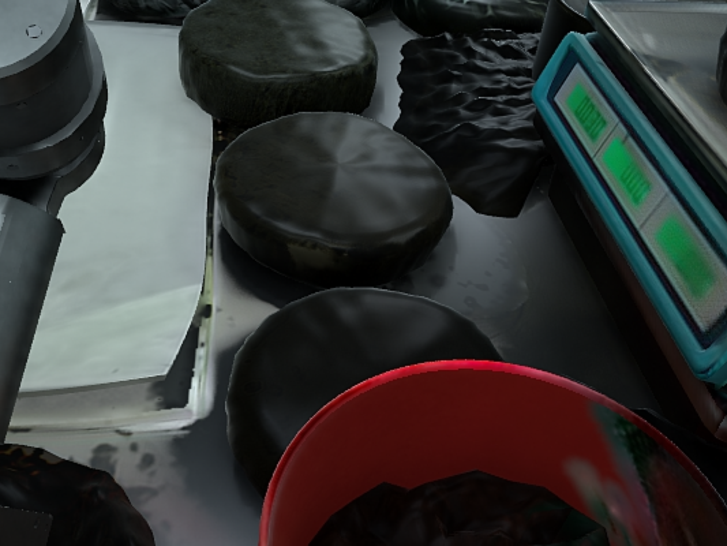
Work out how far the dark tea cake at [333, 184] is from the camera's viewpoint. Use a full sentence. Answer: The dark tea cake at [333, 184] sits 0.644 m from the camera.
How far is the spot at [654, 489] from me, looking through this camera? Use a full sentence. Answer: The distance between the lens and the spot at [654, 489] is 0.324 m.
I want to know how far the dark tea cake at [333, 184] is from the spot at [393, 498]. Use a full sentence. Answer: The dark tea cake at [333, 184] and the spot at [393, 498] sit about 0.335 m from each other.
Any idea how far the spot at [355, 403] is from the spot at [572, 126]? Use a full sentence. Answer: The distance of the spot at [355, 403] from the spot at [572, 126] is about 0.408 m.
